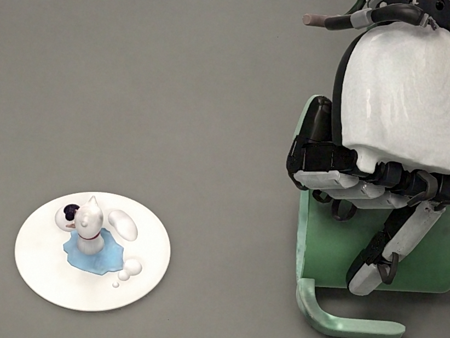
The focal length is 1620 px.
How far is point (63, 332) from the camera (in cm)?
107.3
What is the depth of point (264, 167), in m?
1.181
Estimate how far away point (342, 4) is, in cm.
130.8
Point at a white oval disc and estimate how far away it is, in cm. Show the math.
Pixel: (113, 248)
Endpoints: (14, 252), (170, 252)
Size in pixels = 170 - 14 = 156 px
Physical size ≈ 10.7 cm
Depth = focal length · physical size / size in pixels = 1620 · 10.7 / 156 = 111.1 cm
